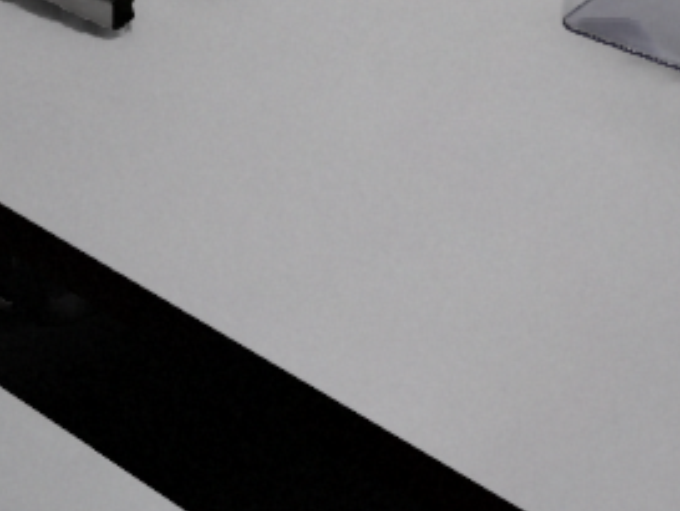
What is the depth value of the point at (113, 292)?
Approx. 48.0 cm.
Can you tell how far the point at (377, 457) is from the camera?
Approx. 42.5 cm.
What depth does the camera see the point at (337, 432) at?
Approx. 43.3 cm.
depth from camera for the point at (36, 233)
Approx. 49.5 cm.
